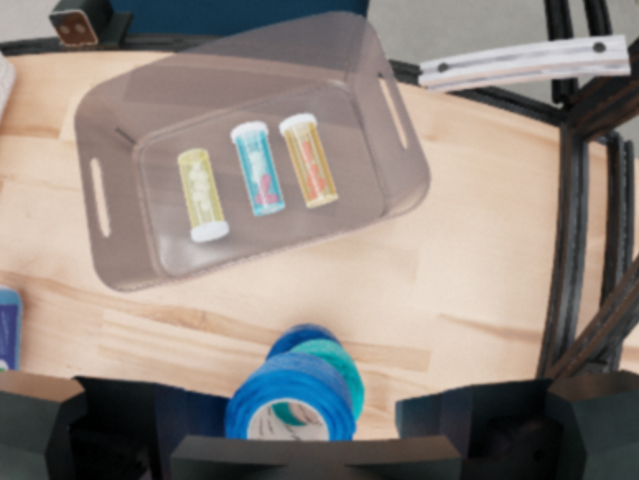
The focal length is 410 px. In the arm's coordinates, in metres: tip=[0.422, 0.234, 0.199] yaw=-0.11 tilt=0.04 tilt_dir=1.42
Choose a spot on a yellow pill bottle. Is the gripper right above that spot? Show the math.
Yellow pill bottle: pixel (191, 162)
Where the gripper would land: (315, 360)
Offset right in the image ≈ -0.087 m
Offset up in the image ≈ 0.138 m
Image right, in the arm's axes = (cos(yaw), sin(yaw)) = (cos(-0.11), sin(-0.11)) = (0.994, -0.110)
Image up, in the arm's axes = (-sin(yaw), cos(yaw)) = (0.110, 0.994)
Move = offset right · image right + offset up · image up = -0.087 · (0.994, -0.110) + 0.138 · (0.110, 0.994) = (-0.071, 0.147) m
New position = tip + move = (0.422, 0.234) + (-0.071, 0.147) = (0.351, 0.381) m
Length of the move = √((-0.071)² + 0.147²) = 0.163 m
Lined up (within 0.02 m)? 0.163 ≥ 0.02, so no
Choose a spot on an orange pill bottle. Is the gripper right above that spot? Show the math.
Orange pill bottle: pixel (318, 195)
Where the gripper would land: (315, 360)
Offset right in the image ≈ 0.002 m
Offset up in the image ≈ 0.114 m
Image right, in the arm's axes = (cos(yaw), sin(yaw)) = (cos(-0.11), sin(-0.11)) = (0.994, -0.110)
Image up, in the arm's axes = (-sin(yaw), cos(yaw)) = (0.110, 0.994)
Move = offset right · image right + offset up · image up = 0.002 · (0.994, -0.110) + 0.114 · (0.110, 0.994) = (0.015, 0.113) m
New position = tip + move = (0.422, 0.234) + (0.015, 0.113) = (0.437, 0.347) m
Length of the move = √(0.015² + 0.113²) = 0.114 m
Lined up (within 0.02 m)? 0.114 ≥ 0.02, so no
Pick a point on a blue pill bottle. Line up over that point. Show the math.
Blue pill bottle: pixel (252, 155)
Where the gripper would land: (315, 360)
Offset right in the image ≈ -0.044 m
Offset up in the image ≈ 0.141 m
Image right, in the arm's axes = (cos(yaw), sin(yaw)) = (cos(-0.11), sin(-0.11)) = (0.994, -0.110)
Image up, in the arm's axes = (-sin(yaw), cos(yaw)) = (0.110, 0.994)
Move = offset right · image right + offset up · image up = -0.044 · (0.994, -0.110) + 0.141 · (0.110, 0.994) = (-0.028, 0.145) m
New position = tip + move = (0.422, 0.234) + (-0.028, 0.145) = (0.394, 0.379) m
Length of the move = √((-0.028)² + 0.145²) = 0.148 m
Lined up before moving (within 0.02 m)? 0.148 ≥ 0.02, so no
